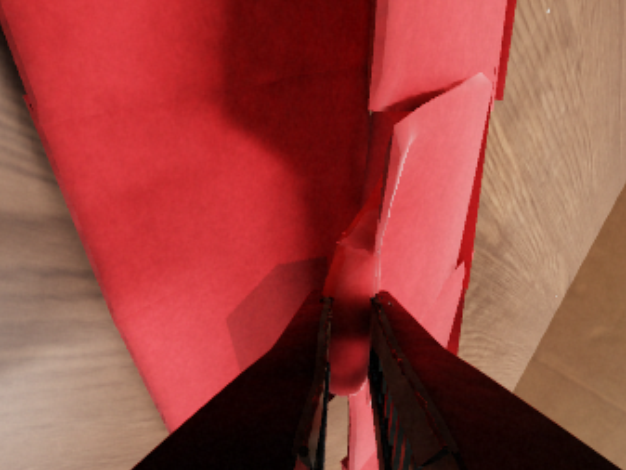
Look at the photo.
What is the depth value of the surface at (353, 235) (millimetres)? About 98 millimetres
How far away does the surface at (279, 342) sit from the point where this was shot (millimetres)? About 71 millimetres
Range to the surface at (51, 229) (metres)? About 0.135 metres
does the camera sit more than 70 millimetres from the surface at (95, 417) Yes
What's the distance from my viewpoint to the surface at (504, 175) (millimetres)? About 368 millimetres
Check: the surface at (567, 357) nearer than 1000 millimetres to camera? Yes
